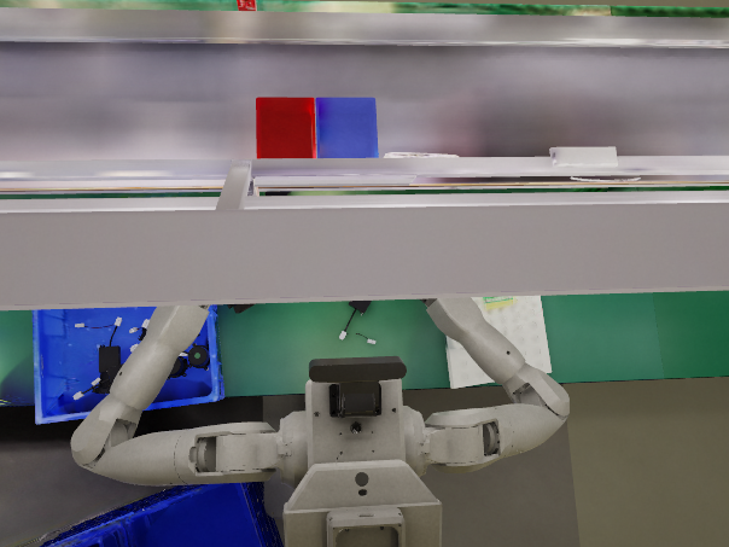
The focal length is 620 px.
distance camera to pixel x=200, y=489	1.86 m
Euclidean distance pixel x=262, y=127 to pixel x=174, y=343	0.54 m
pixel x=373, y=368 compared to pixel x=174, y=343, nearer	Pixel x=373, y=368
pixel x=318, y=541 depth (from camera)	1.05 m
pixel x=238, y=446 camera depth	1.21 m
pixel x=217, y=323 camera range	1.86 m
